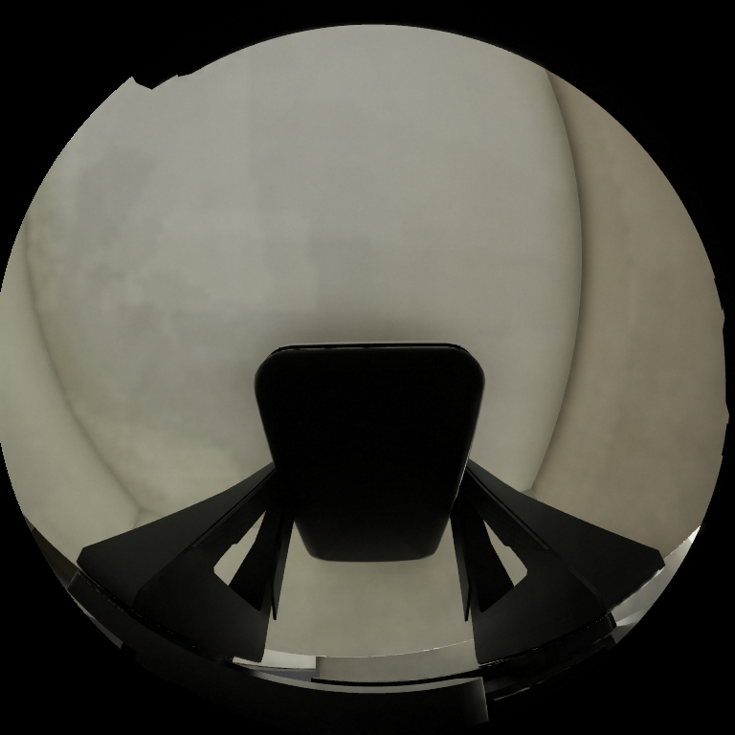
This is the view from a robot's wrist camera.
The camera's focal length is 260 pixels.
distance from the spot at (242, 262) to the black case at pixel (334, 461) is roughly 7.0 centimetres
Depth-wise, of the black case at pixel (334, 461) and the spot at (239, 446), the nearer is the black case at pixel (334, 461).
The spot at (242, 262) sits 7.4 centimetres from the camera.
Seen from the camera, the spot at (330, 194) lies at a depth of 6.7 centimetres.
